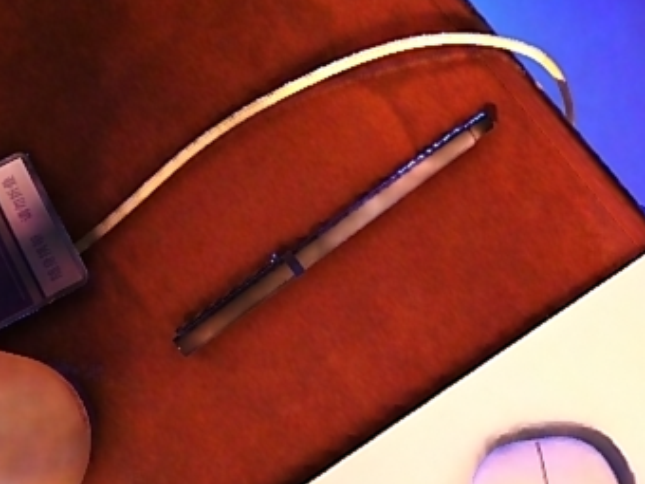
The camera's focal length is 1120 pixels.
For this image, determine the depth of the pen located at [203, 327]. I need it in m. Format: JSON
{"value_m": 0.417}

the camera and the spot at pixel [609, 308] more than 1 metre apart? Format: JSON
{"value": false}

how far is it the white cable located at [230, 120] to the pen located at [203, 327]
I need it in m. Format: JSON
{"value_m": 0.079}

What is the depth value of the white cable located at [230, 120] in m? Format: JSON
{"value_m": 0.430}

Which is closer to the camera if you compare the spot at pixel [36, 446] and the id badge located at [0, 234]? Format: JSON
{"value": "spot at pixel [36, 446]"}

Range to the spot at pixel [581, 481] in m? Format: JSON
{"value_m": 0.395}

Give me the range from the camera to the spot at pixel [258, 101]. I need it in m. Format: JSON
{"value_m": 0.430}

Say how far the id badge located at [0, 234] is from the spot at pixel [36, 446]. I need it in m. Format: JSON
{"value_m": 0.118}

